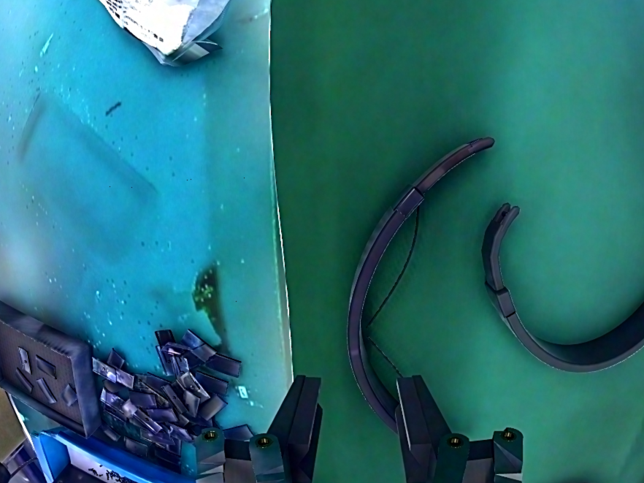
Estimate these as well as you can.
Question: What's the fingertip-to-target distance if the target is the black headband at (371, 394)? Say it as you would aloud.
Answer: Sixty-three millimetres

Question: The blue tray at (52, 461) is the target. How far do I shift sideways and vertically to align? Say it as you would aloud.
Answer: Three hundred forty-six millimetres to the left, one hundred eighty-two millimetres down

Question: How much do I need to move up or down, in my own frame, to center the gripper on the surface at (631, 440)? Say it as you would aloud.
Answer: One hundred fifty-five millimetres down

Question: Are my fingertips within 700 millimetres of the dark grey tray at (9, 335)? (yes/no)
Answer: Yes

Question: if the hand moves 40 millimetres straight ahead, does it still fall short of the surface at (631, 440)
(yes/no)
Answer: Yes

